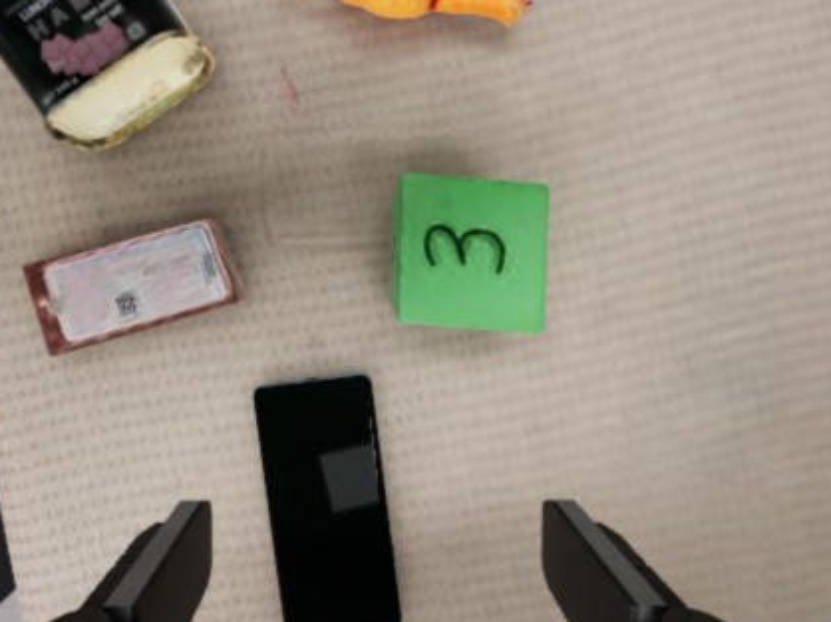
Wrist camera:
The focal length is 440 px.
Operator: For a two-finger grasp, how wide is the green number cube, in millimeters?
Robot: 74
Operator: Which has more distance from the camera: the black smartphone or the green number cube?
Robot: black smartphone
